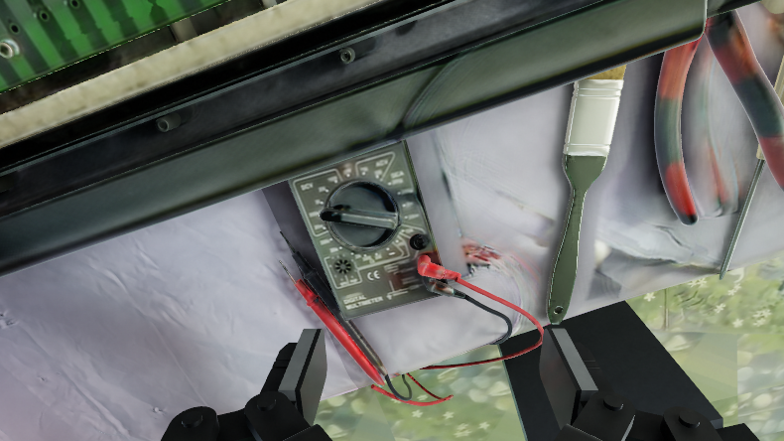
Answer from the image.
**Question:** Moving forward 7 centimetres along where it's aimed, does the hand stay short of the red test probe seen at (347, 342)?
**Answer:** Yes.

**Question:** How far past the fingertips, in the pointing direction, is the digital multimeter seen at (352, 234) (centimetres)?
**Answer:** 8 centimetres.

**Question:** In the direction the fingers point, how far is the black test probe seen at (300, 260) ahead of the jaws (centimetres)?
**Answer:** 9 centimetres.

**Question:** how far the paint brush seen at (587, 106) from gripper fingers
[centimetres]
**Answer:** 14 centimetres.

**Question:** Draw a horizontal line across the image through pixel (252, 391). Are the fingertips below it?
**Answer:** No.

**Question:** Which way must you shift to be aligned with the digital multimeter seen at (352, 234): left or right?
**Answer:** Left.

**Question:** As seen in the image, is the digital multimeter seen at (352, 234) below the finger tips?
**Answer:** No.

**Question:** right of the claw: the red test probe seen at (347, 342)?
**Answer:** No.

